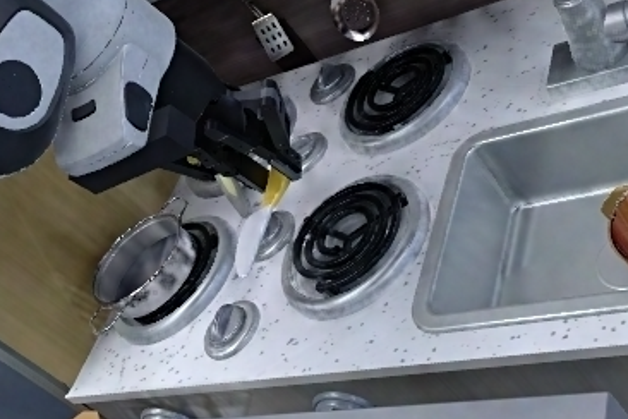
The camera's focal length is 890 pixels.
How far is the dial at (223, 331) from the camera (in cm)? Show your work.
Real size ~ 3.5 cm
Endpoints: (216, 346), (236, 305)
Size in pixels = sqrt((236 - 216)**2 + (346 - 305)**2) = 46 px
Distance = focal length * real size / size in pixels = 890 * 3.5 / 46 = 67.7 cm
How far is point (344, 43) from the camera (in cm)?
92.1
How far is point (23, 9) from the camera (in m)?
0.506
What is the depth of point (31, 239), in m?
0.781
